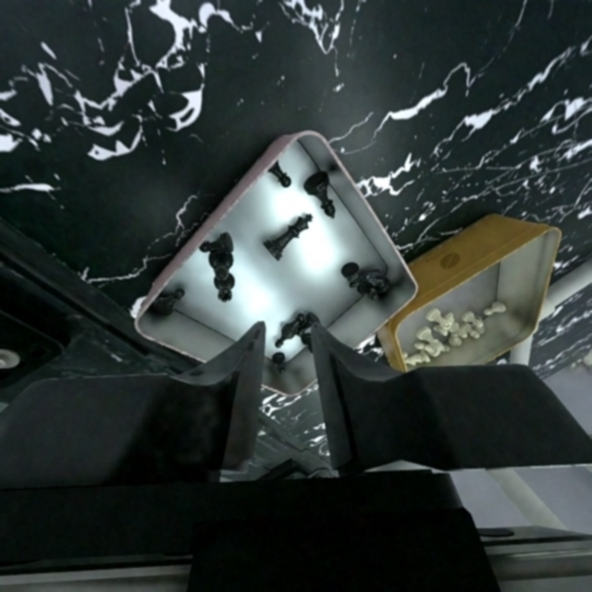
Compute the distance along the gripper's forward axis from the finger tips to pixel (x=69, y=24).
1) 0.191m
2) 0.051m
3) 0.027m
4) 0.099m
4

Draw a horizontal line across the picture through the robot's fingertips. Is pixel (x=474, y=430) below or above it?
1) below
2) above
1

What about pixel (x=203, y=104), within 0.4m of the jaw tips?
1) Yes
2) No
1

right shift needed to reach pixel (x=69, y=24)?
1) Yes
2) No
2

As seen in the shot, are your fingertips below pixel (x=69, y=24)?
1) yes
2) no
1

